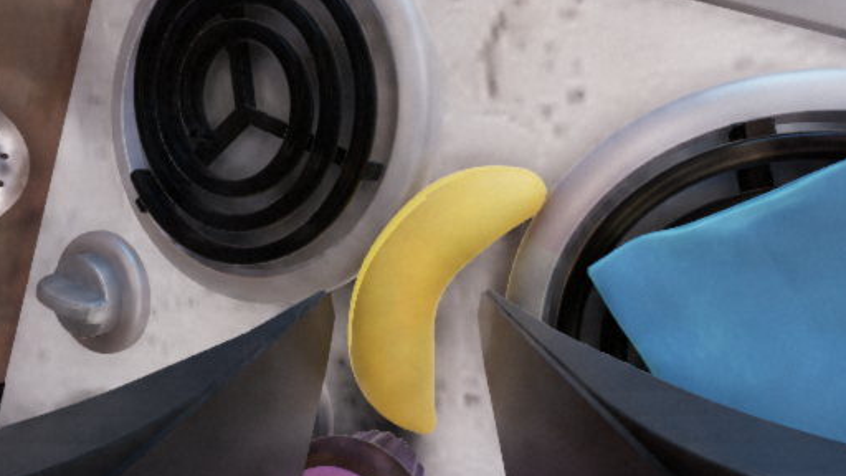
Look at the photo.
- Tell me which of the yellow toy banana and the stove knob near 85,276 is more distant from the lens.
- The stove knob
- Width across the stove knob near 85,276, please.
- Around 3.6 cm
